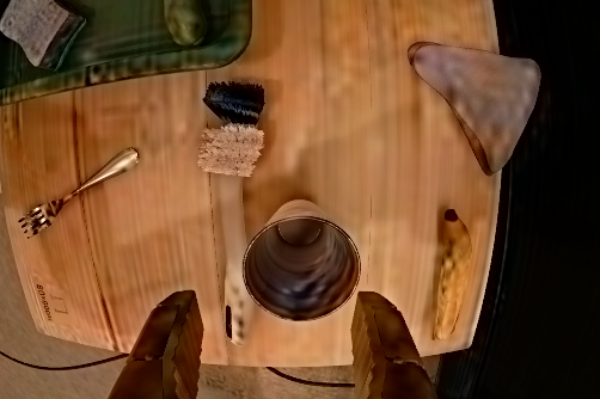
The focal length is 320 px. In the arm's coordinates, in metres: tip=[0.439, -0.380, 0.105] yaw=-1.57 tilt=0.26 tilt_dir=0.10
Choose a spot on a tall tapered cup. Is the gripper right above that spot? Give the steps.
Tall tapered cup: at (311, 277)
Where the gripper would land: (286, 212)
Offset right in the image ≈ 0.021 m
Offset up in the image ≈ -0.039 m
Image right, in the arm's axes = (cos(yaw), sin(yaw)) = (cos(-1.57), sin(-1.57)) = (0.001, -1.000)
Image up, in the arm's axes = (-sin(yaw), cos(yaw)) = (1.000, 0.001)
Move = offset right × image right + offset up × image up = 0.021 × (0.001, -1.000) + (-0.039) × (1.000, 0.001) = (-0.039, -0.021) m
Goal = tip + move = (0.439, -0.380) + (-0.039, -0.021) = (0.400, -0.401) m
Length of the move = √((-0.039)² + (-0.021)²) = 0.044 m
Lined up (within 0.02 m)? 0.044 ≥ 0.02, so no
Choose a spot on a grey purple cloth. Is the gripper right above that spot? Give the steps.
Grey purple cloth: at (502, 105)
Where the gripper would land: (286, 212)
Offset right in the image ≈ 0.216 m
Offset up in the image ≈ 0.107 m
Image right, in the arm's axes = (cos(yaw), sin(yaw)) = (cos(-1.57), sin(-1.57)) = (0.001, -1.000)
Image up, in the arm's axes = (-sin(yaw), cos(yaw)) = (1.000, 0.001)
Move = offset right × image right + offset up × image up = 0.216 × (0.001, -1.000) + 0.107 × (1.000, 0.001) = (0.107, -0.216) m
Goal = tip + move = (0.439, -0.380) + (0.107, -0.216) = (0.546, -0.596) m
Length of the move = √(0.107² + (-0.216)²) = 0.241 m
Lined up (within 0.02 m)? 0.241 ≥ 0.02, so no
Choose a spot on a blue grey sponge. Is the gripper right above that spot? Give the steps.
Blue grey sponge: at (50, 16)
Where the gripper would land: (286, 212)
Offset right in the image ≈ -0.231 m
Offset up in the image ≈ 0.201 m
Image right, in the arm's axes = (cos(yaw), sin(yaw)) = (cos(-1.57), sin(-1.57)) = (0.001, -1.000)
Image up, in the arm's axes = (-sin(yaw), cos(yaw)) = (1.000, 0.001)
Move = offset right × image right + offset up × image up = -0.231 × (0.001, -1.000) + 0.201 × (1.000, 0.001) = (0.201, 0.231) m
Goal = tip + move = (0.439, -0.380) + (0.201, 0.231) = (0.640, -0.149) m
Length of the move = √(0.201² + 0.231²) = 0.306 m
Lined up (within 0.02 m)? 0.306 ≥ 0.02, so no
